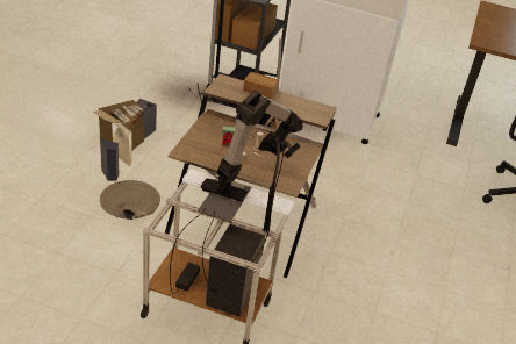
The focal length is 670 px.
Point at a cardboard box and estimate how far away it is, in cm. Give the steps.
Position in the image: (253, 80)
Opposite edges: (244, 80), (276, 89)
Size in the image = sqrt((276 - 244)^2 + (89 - 80)^2) = 33 px
True size: about 16.6 cm
Distance = focal length * true size / size in the image = 670 * 16.6 / 33 = 337.0 cm
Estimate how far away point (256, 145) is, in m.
3.192
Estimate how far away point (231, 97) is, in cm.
330.3
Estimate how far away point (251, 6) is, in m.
4.308
